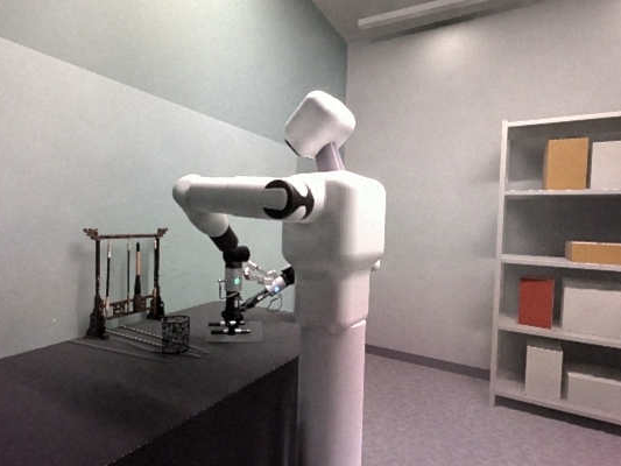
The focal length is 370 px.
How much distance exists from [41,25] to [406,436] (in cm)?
237.7

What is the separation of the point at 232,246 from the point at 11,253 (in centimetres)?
63.3

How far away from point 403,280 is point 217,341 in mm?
2174

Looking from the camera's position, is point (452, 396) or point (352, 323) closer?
point (352, 323)

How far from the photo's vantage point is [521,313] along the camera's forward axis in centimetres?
239.8

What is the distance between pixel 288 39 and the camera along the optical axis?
2.38 metres

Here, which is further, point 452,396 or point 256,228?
point 452,396

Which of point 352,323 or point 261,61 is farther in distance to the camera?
point 261,61

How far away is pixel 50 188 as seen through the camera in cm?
111.5

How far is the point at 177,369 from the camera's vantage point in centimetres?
98.6

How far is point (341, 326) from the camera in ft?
2.86

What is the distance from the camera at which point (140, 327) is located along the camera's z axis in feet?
4.39

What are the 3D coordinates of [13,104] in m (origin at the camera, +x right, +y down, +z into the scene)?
(-0.852, -0.368, 1.016)

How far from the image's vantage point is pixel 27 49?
1043mm

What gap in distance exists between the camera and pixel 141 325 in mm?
1366

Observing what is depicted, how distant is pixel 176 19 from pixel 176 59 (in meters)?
0.17

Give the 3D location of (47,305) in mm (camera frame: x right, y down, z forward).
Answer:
(-829, 230, 1120)
